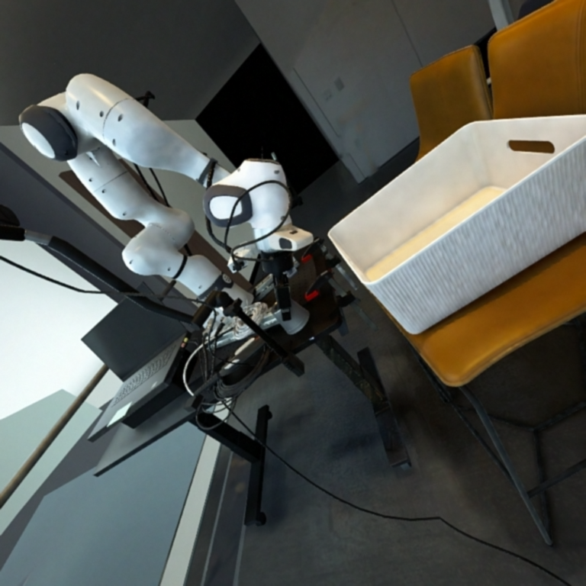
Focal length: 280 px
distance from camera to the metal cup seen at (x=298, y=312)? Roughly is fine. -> 0.68 m
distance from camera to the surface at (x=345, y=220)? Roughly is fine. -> 0.67 m
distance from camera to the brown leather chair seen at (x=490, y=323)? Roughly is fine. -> 0.43 m
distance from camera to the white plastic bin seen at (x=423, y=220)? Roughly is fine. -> 0.69 m
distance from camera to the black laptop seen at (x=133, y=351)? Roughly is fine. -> 1.10 m
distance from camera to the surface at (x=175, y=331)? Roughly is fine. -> 1.05 m
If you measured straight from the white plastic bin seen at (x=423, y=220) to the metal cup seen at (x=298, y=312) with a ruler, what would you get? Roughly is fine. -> 0.38 m
